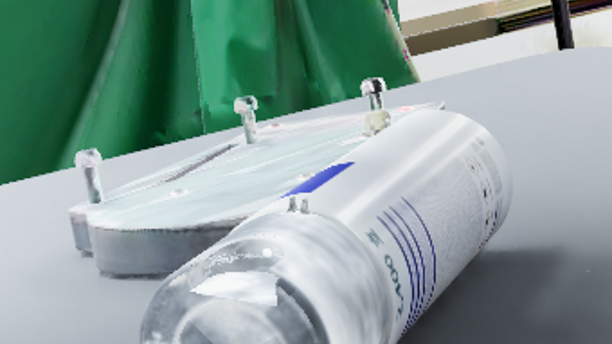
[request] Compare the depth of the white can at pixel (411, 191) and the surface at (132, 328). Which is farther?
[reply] The surface at (132, 328)
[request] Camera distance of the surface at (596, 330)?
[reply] Approx. 45.1 cm
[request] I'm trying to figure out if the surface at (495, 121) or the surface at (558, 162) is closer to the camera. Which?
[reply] The surface at (558, 162)
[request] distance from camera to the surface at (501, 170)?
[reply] Approx. 55.1 cm
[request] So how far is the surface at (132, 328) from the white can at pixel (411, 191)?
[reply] Approx. 14.9 cm
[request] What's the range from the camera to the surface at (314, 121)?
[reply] Approx. 87.9 cm
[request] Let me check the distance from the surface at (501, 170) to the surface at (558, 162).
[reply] Approx. 18.0 cm
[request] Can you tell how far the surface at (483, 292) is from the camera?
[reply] Approx. 51.7 cm
